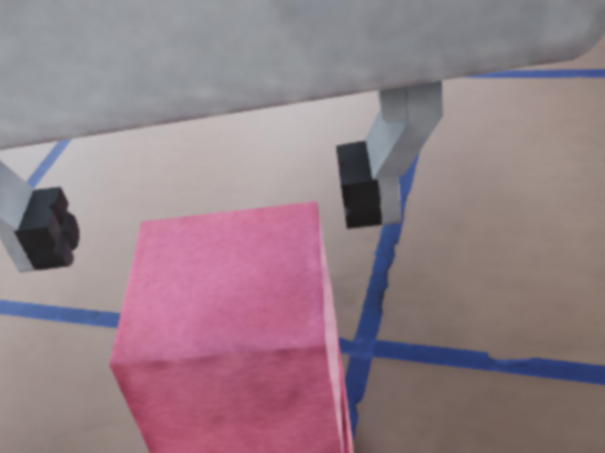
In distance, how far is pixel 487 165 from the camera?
42.2 cm

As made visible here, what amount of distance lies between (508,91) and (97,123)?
367mm

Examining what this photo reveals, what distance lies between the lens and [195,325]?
0.196m

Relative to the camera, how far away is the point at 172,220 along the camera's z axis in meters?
0.232

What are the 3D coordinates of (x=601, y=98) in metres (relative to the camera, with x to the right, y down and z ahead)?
(0.179, -0.077, 0.456)

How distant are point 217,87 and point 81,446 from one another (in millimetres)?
217

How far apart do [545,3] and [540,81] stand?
0.354 metres

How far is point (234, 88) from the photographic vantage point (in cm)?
15.4

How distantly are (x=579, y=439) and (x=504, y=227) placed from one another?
0.124 metres

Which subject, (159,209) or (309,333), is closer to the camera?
(309,333)

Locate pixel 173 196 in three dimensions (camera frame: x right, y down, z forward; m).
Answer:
(-0.078, -0.018, 0.440)

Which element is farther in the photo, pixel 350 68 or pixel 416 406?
pixel 416 406

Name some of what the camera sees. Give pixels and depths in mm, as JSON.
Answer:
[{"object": "pink block", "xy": [246, 309], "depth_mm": 198}]

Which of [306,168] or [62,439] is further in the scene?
[306,168]

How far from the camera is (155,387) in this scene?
196mm

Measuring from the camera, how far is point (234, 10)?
5.66 inches

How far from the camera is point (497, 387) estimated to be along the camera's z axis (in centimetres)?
31.0

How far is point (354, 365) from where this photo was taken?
0.327 meters
